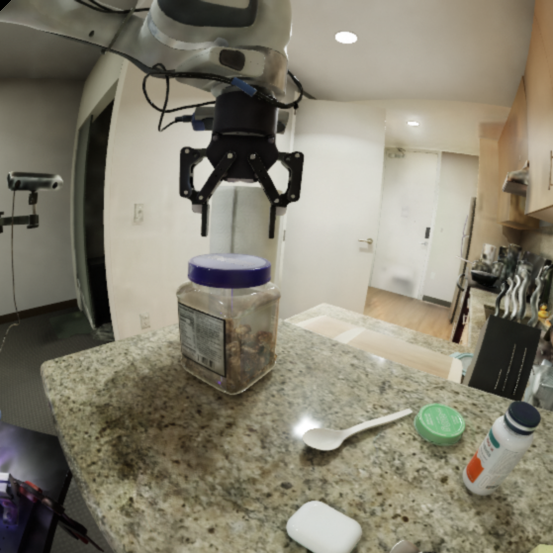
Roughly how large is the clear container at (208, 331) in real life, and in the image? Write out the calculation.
Real size: about 14.1 cm
Edges: (180, 336), (276, 338)
Apparent size = sqrt((276 - 180)^2 + (338 - 336)^2) = 96 px
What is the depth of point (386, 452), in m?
0.263
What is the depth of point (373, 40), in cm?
124.4
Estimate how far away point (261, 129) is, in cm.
25.5
